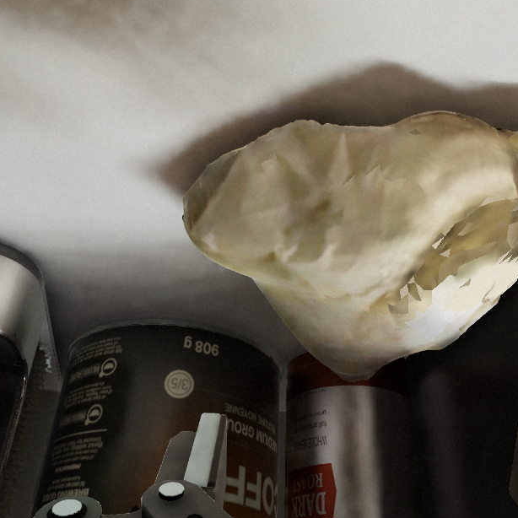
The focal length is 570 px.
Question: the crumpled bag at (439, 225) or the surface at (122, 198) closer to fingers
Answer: the crumpled bag

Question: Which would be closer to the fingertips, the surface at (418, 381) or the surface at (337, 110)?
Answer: the surface at (337, 110)

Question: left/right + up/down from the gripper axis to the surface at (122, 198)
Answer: left: 9.4 cm; up: 6.1 cm

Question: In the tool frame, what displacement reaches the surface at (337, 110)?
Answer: left: 0.1 cm; up: 9.6 cm; forward: 7.1 cm

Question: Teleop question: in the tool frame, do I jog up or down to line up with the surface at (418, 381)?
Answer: down

